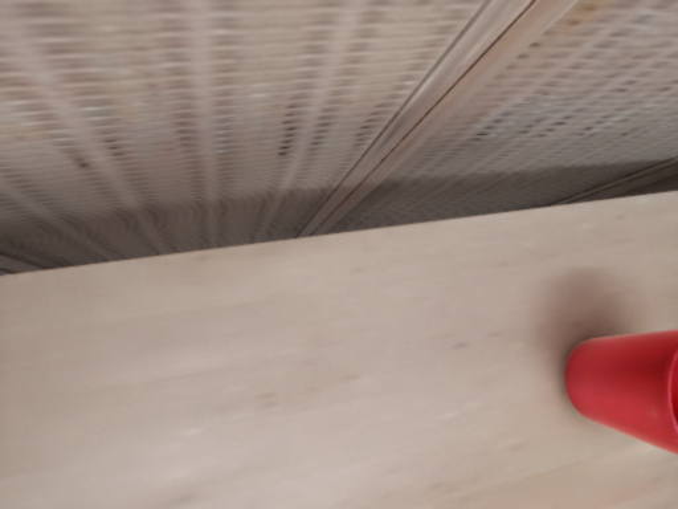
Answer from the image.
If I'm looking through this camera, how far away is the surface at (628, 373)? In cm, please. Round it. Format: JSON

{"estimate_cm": 24}

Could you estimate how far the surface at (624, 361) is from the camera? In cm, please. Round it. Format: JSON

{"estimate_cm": 25}

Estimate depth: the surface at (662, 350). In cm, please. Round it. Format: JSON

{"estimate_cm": 23}

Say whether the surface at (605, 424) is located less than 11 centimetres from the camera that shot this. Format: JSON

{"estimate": false}

